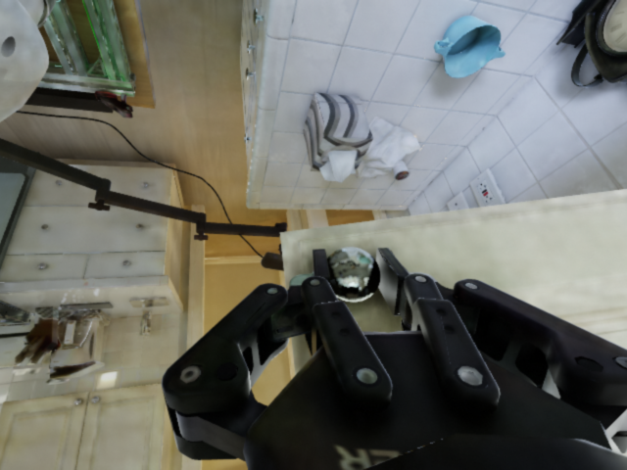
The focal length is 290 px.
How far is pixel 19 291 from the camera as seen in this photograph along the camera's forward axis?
4.426ft

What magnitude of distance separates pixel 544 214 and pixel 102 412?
78.73 inches

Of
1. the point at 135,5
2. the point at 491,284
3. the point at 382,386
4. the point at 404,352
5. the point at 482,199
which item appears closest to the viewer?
the point at 382,386

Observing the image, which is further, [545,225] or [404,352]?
[545,225]

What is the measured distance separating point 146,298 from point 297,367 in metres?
1.822

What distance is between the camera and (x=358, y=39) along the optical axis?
566mm

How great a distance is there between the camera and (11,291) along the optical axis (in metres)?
1.340

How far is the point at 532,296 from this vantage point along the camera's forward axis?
6.98 inches

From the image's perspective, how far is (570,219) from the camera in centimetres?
19.7

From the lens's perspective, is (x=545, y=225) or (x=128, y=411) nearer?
(x=545, y=225)

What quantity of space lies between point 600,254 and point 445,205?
84.4 cm

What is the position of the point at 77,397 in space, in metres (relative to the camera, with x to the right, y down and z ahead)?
(-1.224, 0.839, 1.459)

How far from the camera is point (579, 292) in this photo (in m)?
0.180

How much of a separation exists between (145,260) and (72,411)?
825mm

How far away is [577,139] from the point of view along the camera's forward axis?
0.634 m

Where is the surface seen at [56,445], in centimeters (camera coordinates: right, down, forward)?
(-124.5, 101.4, 135.5)

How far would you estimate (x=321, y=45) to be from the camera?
0.564 meters
